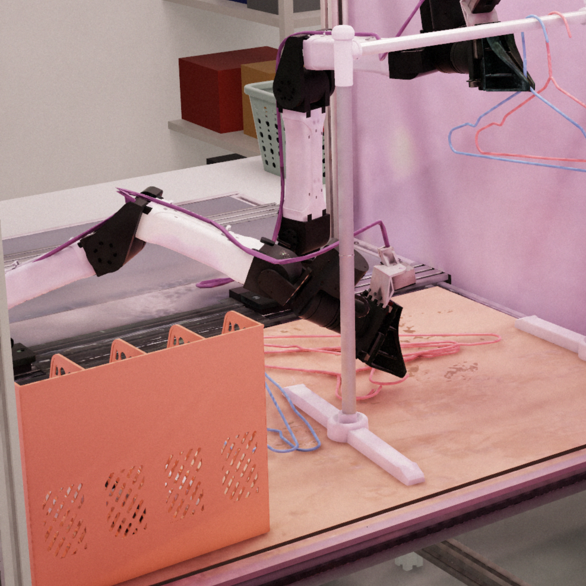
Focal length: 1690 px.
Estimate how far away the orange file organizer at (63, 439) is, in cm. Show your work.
Physical size ≈ 28.3 cm
Edges: (117, 339), (173, 564)
Size in pixels = sqrt((173 - 117)^2 + (564 - 339)^2) = 232 px
Depth = focal length * physical size / size in pixels = 1690 * 28.3 / 232 = 206.2 cm
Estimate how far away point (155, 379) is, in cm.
197.3
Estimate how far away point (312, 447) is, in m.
2.363
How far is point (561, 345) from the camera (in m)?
2.743
